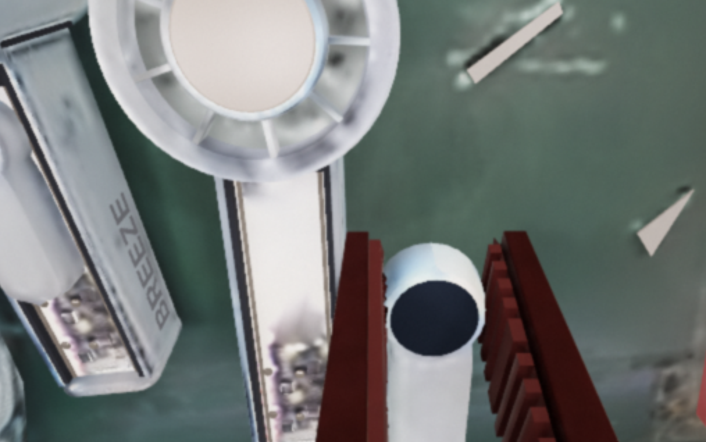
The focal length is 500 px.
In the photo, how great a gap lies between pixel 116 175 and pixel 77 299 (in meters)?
0.036

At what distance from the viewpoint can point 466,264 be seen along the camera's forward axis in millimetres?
91

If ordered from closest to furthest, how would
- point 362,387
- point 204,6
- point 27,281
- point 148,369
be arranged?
point 362,387
point 204,6
point 27,281
point 148,369

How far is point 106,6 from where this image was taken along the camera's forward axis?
0.289ft

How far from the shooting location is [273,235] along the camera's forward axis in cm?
12.9

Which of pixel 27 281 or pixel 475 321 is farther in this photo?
pixel 27 281

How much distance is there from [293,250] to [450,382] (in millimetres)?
54

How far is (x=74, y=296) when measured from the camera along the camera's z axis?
0.146m

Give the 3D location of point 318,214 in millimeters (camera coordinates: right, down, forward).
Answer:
(-8, -2, 126)

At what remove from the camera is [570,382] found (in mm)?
64

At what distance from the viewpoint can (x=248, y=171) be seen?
0.099 m

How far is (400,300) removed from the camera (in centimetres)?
8.7

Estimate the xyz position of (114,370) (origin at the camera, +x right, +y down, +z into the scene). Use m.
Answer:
(-0.074, 0.046, 0.160)

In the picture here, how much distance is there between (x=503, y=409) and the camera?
76 millimetres

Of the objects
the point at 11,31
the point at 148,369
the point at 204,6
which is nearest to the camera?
the point at 204,6

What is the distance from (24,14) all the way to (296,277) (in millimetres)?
83

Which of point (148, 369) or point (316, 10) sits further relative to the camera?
point (148, 369)

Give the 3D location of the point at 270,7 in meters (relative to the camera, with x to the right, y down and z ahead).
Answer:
(-0.014, -0.036, 0.086)

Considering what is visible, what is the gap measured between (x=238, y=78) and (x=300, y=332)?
7.5cm

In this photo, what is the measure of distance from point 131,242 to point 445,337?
10.4 centimetres

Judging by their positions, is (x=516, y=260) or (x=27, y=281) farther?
(x=27, y=281)

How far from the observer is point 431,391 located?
95 mm

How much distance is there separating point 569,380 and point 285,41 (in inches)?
2.74
